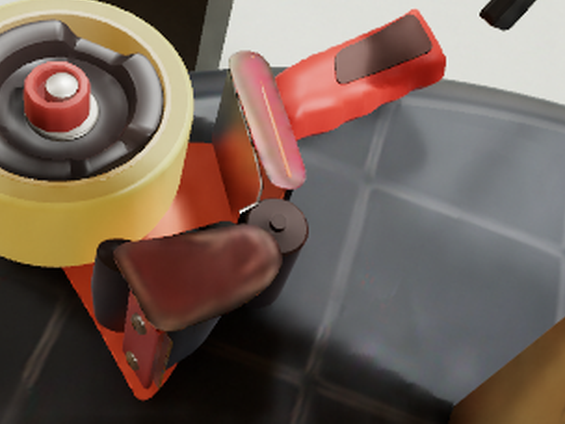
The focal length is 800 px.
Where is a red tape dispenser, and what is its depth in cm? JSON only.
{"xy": [227, 229], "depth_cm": 27.6}
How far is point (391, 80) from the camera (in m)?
0.36
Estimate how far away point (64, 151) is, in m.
0.30
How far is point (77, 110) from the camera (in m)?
0.29
